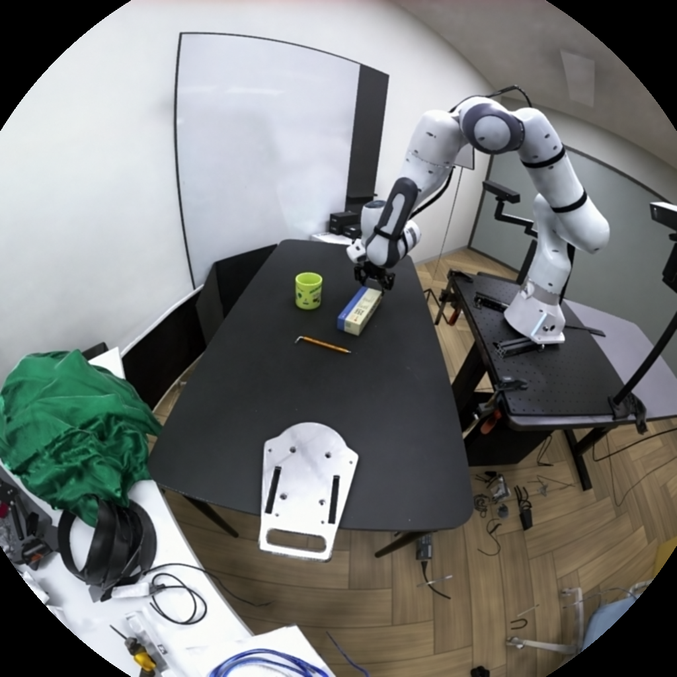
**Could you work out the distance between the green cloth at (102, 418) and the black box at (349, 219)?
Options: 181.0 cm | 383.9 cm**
181.0 cm

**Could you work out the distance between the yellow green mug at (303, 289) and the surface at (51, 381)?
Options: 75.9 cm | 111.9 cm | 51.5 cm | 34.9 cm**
75.9 cm

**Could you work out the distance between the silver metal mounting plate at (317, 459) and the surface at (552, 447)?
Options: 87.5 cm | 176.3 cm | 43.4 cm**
176.3 cm

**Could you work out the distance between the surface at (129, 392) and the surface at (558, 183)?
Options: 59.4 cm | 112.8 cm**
112.8 cm

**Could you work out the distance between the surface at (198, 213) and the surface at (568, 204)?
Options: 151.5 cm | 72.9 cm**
151.5 cm

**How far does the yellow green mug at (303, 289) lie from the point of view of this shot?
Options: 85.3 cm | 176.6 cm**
85.3 cm

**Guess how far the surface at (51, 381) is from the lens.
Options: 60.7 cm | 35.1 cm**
35.1 cm

